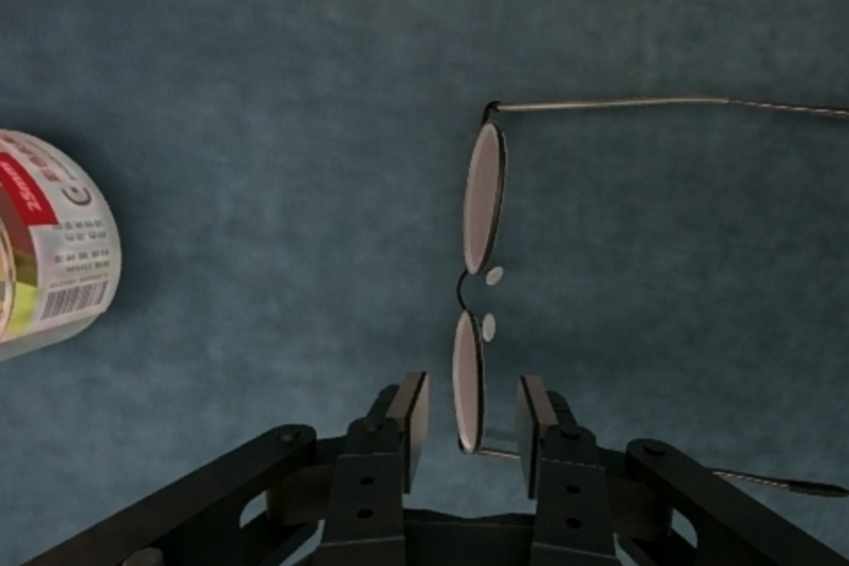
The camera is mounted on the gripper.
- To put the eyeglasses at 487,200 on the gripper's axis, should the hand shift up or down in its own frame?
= up
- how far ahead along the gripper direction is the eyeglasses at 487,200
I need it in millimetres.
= 11
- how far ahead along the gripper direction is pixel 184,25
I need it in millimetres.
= 52
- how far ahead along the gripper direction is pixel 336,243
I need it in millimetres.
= 52
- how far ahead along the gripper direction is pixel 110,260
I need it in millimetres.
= 45
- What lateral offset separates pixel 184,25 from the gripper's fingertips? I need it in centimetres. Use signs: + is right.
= -11.0
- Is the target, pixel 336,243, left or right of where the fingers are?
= left
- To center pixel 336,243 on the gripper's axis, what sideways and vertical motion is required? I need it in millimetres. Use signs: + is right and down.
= [-57, -49]
